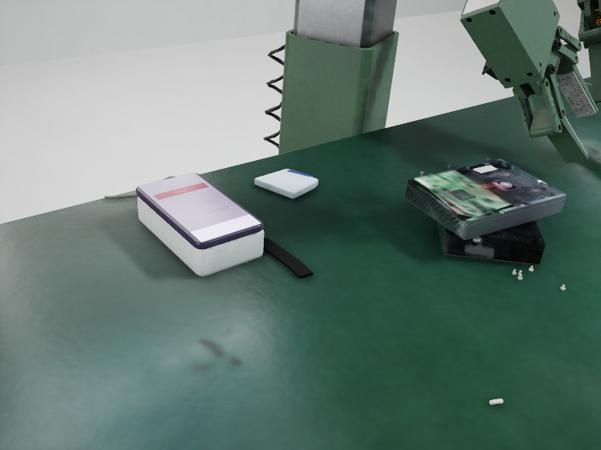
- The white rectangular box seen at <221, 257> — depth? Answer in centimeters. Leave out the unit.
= 63.3
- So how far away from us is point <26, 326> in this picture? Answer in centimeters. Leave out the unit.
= 55.4
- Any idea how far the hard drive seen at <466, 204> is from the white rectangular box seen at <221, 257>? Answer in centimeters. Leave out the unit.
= 26.1
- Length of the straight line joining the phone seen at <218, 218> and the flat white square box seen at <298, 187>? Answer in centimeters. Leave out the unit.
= 16.3
